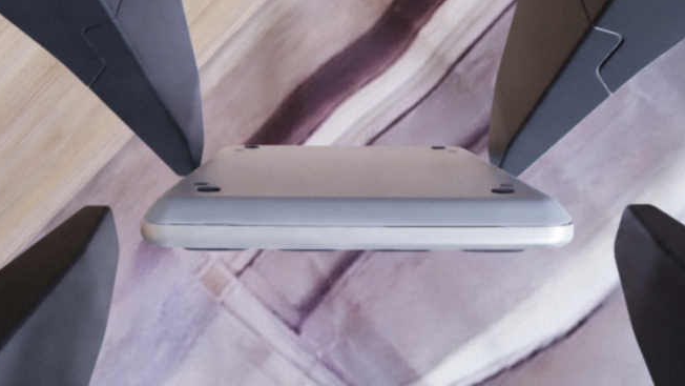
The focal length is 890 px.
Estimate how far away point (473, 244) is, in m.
0.11
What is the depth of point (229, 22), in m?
0.64
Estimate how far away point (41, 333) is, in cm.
10.9
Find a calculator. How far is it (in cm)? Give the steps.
Pixel: (254, 208)
Opposite edges: (158, 197), (556, 199)
Size in pixels = sqrt((556 - 158)^2 + (199 - 197)^2) = 398 px
Real size: about 5.2 cm
Distance from the camera = focal length * real size / size in pixels = 890 * 5.2 / 398 = 11.6 cm
